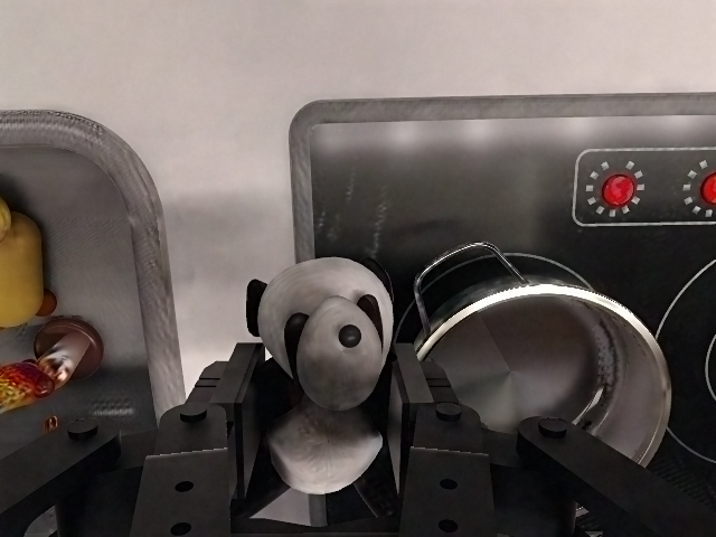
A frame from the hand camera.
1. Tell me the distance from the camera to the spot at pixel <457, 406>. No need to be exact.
about 0.11 m
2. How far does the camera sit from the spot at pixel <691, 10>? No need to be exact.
about 0.21 m
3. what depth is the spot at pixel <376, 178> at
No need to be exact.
about 0.22 m
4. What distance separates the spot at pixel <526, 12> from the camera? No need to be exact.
about 0.21 m
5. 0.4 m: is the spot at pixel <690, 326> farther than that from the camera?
no
